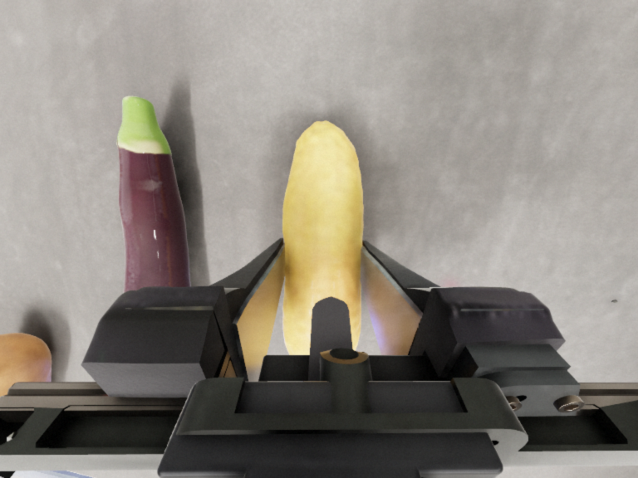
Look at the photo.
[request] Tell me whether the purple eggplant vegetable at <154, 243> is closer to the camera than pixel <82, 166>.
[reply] Yes.
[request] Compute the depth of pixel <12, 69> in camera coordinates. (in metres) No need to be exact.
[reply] It's about 0.17 m away.
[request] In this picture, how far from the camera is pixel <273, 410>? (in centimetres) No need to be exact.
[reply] It's 4 cm away.
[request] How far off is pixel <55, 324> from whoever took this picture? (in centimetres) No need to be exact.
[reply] Roughly 21 cm.
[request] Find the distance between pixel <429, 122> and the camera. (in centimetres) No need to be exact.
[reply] Looks like 13 cm.
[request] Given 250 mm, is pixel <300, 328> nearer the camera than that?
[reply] Yes.
